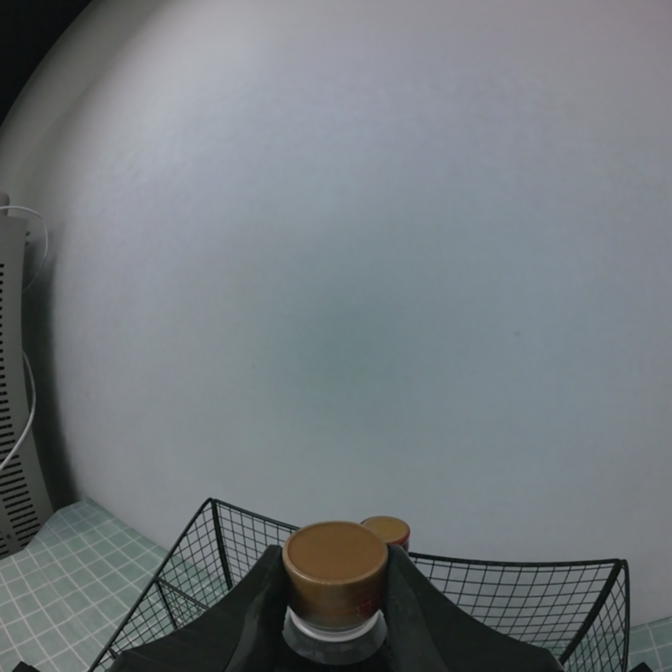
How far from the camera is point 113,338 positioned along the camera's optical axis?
450mm

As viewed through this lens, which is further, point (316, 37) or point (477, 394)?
point (316, 37)

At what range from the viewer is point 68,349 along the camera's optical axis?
52.6 centimetres

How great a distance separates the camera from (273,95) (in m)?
0.326

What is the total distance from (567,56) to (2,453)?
109.0cm

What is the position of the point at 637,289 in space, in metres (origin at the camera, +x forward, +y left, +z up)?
(0.206, -0.272, 0.042)

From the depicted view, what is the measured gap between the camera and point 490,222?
0.836 ft

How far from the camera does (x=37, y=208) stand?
2.062 ft

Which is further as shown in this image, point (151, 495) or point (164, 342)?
point (151, 495)

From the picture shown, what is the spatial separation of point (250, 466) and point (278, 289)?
0.682 ft

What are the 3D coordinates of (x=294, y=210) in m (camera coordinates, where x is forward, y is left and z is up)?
(0.322, 0.043, 0.130)

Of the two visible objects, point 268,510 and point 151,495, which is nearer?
point 268,510

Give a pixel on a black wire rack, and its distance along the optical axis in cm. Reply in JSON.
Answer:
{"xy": [617, 564], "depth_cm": 13.0}

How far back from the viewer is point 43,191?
2.015ft

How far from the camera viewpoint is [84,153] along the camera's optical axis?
20.12 inches

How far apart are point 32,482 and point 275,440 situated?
0.622 m

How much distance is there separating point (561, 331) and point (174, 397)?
0.449m

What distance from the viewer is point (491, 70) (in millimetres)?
236
